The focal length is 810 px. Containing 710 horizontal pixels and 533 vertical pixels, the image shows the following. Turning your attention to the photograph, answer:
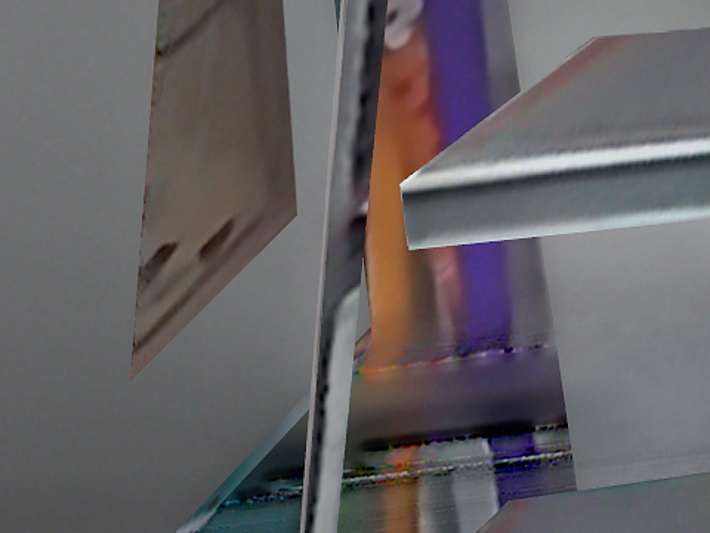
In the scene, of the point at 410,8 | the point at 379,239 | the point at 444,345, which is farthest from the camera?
the point at 444,345

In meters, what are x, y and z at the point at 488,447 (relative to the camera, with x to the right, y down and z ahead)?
(0.103, 0.140, 0.632)

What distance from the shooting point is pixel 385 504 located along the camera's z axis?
651mm

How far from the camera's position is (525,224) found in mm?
365

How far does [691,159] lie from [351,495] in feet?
1.294

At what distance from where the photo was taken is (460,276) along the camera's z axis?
56.8cm

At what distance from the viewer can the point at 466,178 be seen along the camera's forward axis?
0.354 m

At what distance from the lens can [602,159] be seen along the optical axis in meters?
0.356

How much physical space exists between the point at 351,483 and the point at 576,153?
374 mm

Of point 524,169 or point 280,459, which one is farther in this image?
point 280,459

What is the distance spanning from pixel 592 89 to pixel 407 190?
0.087 metres

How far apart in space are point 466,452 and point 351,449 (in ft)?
0.294

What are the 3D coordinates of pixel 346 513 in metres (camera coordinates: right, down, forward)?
(-0.007, 0.198, 0.652)

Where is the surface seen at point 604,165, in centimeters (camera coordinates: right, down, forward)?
(10.8, -4.4, 35.7)

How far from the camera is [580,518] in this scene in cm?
42.2

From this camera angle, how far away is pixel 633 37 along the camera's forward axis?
0.336 meters

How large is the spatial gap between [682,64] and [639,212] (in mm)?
65

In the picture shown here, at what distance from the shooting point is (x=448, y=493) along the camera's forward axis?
65.0 cm

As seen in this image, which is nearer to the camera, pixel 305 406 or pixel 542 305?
pixel 542 305

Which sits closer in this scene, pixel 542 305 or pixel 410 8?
pixel 410 8

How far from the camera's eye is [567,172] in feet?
1.171

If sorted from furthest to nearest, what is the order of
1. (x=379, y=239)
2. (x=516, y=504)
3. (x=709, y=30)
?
1. (x=379, y=239)
2. (x=516, y=504)
3. (x=709, y=30)

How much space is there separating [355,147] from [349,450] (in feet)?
1.096
